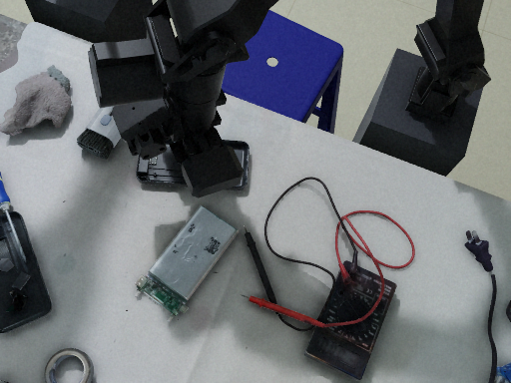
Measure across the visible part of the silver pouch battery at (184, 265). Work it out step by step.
Real size ≈ 12.9 cm
Endpoints: (156, 302), (221, 219)
Size in the image = √((221 − 156)² + (302 − 219)²) = 105 px
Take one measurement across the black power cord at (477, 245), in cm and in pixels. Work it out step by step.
Real size ≈ 4.7 cm
Endpoints: (466, 231), (490, 261)
Size in the image = √((490 − 466)² + (261 − 231)²) = 38 px
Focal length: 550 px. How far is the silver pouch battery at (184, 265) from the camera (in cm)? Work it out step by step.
Depth = focal length × real size / size in the image = 550 × 12.9 / 105 = 67.6 cm
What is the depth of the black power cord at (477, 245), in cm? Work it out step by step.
Depth = focal length × real size / size in the image = 550 × 4.7 / 38 = 68.0 cm
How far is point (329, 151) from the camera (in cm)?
76.5
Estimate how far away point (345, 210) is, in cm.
73.2
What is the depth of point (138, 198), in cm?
71.9
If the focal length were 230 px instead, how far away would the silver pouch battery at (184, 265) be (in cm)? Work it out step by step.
Depth = focal length × real size / size in the image = 230 × 12.9 / 105 = 28.3 cm
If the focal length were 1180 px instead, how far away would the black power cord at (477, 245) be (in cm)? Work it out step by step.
Depth = focal length × real size / size in the image = 1180 × 4.7 / 38 = 145.9 cm
